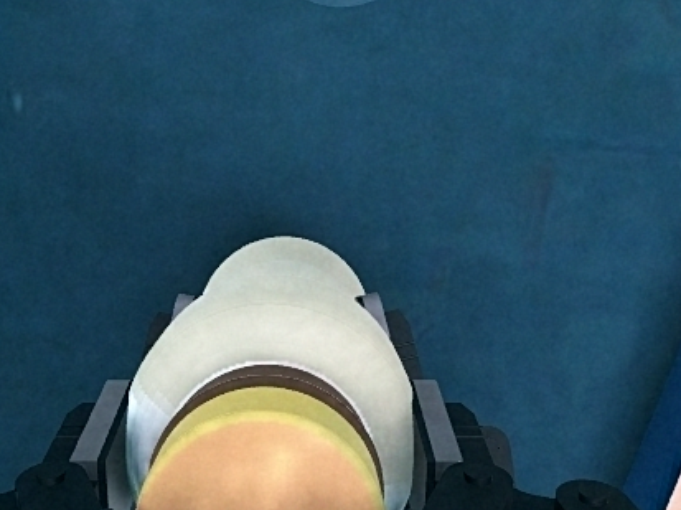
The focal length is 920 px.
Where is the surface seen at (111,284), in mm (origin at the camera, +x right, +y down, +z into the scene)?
(-96, 12, 382)

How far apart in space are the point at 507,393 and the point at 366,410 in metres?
0.238

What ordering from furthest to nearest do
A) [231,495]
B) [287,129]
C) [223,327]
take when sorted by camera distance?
[287,129] → [223,327] → [231,495]

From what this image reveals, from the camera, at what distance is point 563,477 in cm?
41.4

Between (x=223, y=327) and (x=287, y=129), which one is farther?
(x=287, y=129)

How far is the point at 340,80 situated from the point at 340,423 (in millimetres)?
241

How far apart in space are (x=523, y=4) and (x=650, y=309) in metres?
0.141

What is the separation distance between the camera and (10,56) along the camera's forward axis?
0.361m

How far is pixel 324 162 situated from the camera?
0.378 metres

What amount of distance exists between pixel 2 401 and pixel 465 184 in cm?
21.8

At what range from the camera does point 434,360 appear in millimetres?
399

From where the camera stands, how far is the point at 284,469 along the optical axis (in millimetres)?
143

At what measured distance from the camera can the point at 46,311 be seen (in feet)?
1.255

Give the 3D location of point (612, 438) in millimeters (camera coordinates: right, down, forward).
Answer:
(119, 80, 412)

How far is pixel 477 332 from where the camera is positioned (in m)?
0.397

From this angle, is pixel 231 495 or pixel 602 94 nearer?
pixel 231 495

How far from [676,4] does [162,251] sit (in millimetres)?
233

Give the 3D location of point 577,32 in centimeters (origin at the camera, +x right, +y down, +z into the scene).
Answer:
(9.6, -9.0, 37.5)

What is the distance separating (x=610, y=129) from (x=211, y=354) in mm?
258

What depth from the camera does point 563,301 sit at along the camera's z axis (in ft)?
1.303

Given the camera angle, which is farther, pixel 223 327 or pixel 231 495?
pixel 223 327

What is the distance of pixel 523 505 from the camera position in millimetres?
162

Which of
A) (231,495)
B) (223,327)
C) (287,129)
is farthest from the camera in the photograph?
(287,129)
